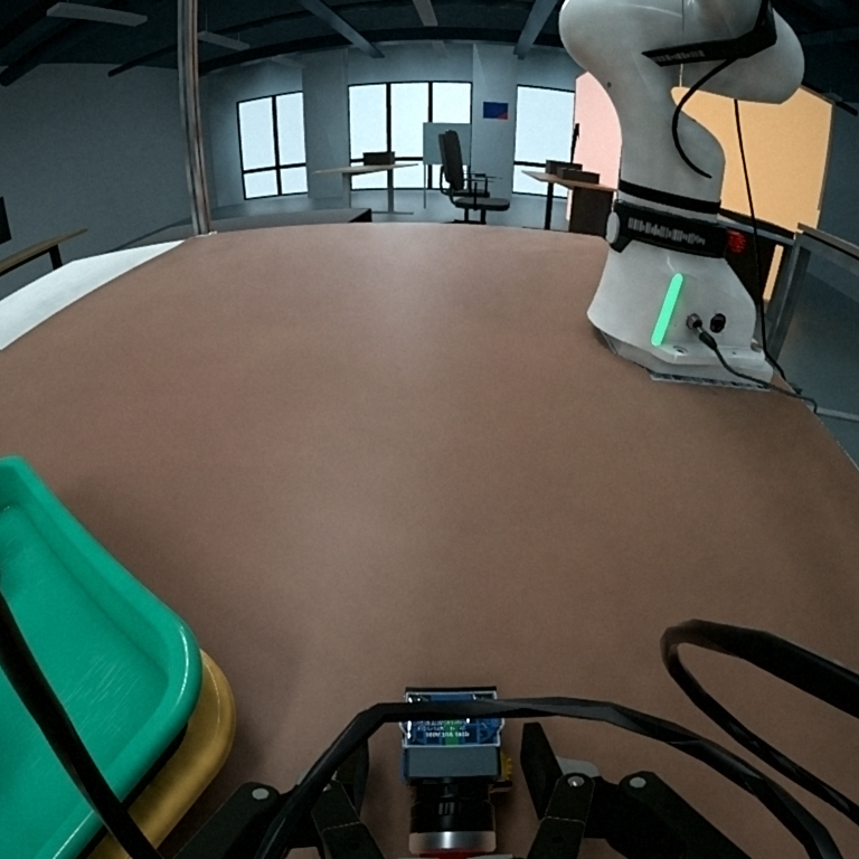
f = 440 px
Q: Left or right: which way must the jaws travel to line up with pixel <780, 530>?
A: right
Q: Left or right: which way must the jaws travel to line up with pixel <197, 461>?
A: left
Q: Left or right: which way must the jaws travel to line up with pixel <351, 389>?
A: left
Q: In the tool frame, what's the up-or-down component of the offset to pixel <780, 530> from the tool axis?
A: up 2.3in
Q: Measure how far pixel <351, 389> sits above or below the gripper's centerline in the wrist view.
A: up 6.9in
